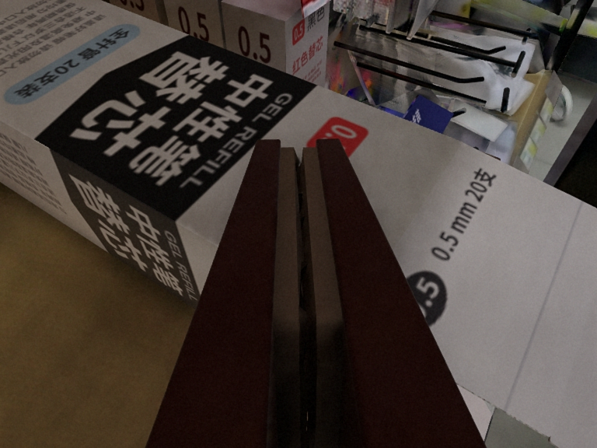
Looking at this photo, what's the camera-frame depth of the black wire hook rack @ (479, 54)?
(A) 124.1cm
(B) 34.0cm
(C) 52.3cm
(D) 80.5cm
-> C
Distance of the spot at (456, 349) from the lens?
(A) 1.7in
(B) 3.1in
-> B
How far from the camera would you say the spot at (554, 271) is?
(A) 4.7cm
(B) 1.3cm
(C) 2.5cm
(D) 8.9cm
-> D
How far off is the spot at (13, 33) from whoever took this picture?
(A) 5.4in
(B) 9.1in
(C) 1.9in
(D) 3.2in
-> A
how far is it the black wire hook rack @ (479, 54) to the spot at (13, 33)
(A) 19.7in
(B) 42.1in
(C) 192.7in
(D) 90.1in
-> A
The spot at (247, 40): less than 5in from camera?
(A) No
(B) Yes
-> A
